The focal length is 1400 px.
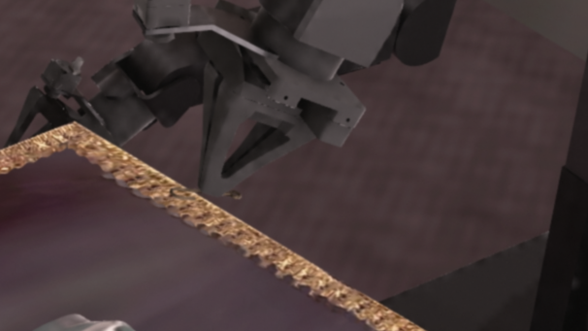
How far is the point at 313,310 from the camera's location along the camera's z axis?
863 mm

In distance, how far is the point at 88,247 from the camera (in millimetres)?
901

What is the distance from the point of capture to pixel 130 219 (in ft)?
3.041

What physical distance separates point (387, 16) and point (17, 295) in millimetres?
284

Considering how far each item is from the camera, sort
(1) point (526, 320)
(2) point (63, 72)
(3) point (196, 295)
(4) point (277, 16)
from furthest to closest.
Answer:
(1) point (526, 320) > (2) point (63, 72) > (3) point (196, 295) > (4) point (277, 16)

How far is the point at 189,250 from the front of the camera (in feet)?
2.965

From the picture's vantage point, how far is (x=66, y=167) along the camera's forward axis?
972 millimetres

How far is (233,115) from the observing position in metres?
0.804

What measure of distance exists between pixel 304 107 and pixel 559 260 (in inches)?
35.33

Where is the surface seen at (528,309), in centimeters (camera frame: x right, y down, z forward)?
(32.2, 19.7, 193.0)

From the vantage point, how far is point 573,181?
5.211 ft

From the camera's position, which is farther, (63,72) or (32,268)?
(63,72)

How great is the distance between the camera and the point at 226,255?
902mm

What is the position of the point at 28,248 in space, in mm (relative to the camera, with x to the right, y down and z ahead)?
(-169, 53, 897)

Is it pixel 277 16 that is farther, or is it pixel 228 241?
pixel 228 241

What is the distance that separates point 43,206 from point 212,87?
0.180 meters

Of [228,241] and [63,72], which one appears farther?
[63,72]

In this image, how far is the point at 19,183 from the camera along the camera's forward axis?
95.3 cm

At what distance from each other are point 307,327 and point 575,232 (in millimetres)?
825

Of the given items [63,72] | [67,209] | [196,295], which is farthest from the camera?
[63,72]

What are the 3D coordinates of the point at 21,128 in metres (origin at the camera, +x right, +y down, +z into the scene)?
(-0.277, -0.038, 1.431)

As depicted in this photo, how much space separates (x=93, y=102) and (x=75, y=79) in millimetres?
65

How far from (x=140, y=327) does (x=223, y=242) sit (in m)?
0.097
